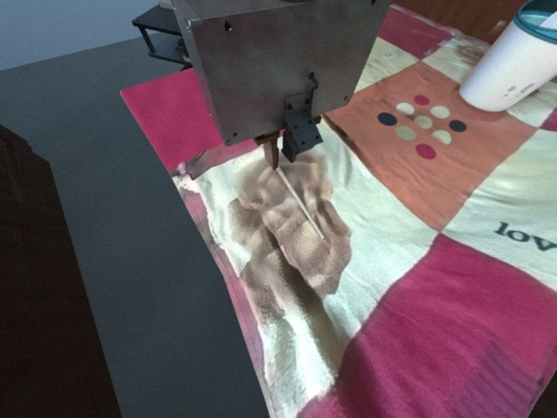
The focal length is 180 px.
I'd like the distance from the camera to the chopstick at (315, 225). Approximately 22.9 cm.
How much distance lies between point (333, 14) and point (184, 7), point to point? Approximately 9.1 cm.
I'd like the distance from the camera to point (184, 7). Approximately 9.4 cm.
Of point (236, 80) and point (200, 34), which one is farther from the camera? Point (236, 80).
Now find how far point (200, 34) is from the chopstick at (315, 225). Approximately 19.9 cm.
